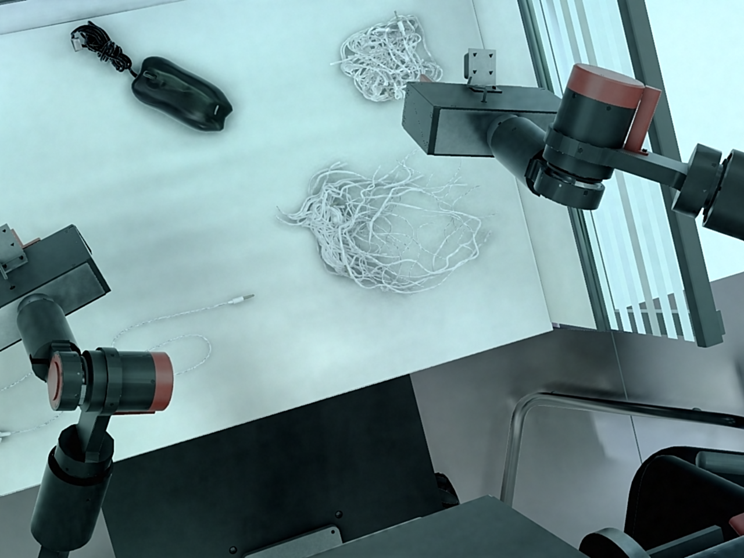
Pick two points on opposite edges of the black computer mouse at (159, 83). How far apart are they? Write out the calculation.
Physical span ~ 19.2 cm
Edge pixels: (71, 38), (226, 117)
Span in the image = sqrt((226 - 71)**2 + (117 - 38)**2) = 174 px
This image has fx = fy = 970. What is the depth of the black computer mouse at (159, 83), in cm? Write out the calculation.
Distance = focal length * physical span / span in the image = 970 * 19.2 / 174 = 107.0 cm
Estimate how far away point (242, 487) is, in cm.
162.2
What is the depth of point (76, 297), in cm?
95.4
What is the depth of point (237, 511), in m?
1.62
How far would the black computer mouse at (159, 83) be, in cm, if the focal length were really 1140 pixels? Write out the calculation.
Distance = focal length * physical span / span in the image = 1140 * 19.2 / 174 = 125.8 cm
